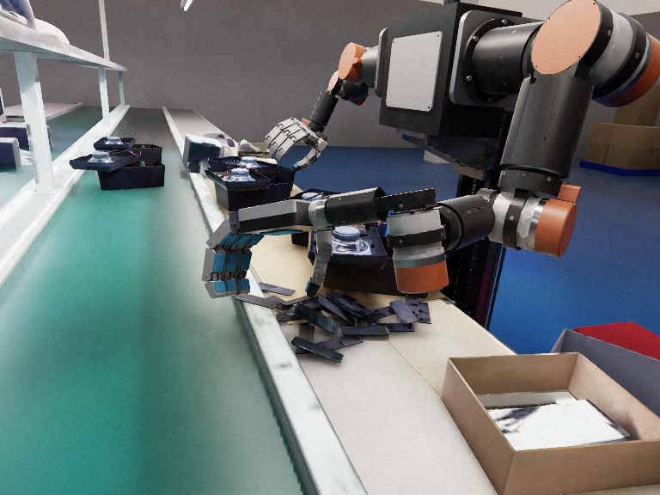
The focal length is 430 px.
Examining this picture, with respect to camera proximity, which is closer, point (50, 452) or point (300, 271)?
point (50, 452)

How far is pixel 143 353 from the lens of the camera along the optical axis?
2.244 ft

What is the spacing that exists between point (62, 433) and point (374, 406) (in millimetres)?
389

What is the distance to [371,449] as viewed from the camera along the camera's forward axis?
20.48 inches

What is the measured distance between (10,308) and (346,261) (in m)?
0.61

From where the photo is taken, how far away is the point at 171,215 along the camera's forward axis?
139.0cm

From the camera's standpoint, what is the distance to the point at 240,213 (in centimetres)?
67.4

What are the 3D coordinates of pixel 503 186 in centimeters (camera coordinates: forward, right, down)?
(71.1, 28.4, -10.1)

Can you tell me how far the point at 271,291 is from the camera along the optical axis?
89.1 centimetres

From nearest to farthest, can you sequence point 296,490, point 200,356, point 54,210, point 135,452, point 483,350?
1. point 296,490
2. point 135,452
3. point 200,356
4. point 483,350
5. point 54,210

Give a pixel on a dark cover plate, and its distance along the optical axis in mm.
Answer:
(259, 302), 802 mm

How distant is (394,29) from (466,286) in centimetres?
77.3

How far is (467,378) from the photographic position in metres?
0.61

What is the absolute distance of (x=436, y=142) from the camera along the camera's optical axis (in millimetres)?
1121

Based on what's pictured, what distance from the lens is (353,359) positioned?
693mm

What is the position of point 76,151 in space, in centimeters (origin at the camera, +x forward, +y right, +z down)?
(222.4, -129.7, -49.1)

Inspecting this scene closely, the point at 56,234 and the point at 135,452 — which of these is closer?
the point at 135,452

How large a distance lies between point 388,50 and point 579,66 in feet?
2.09
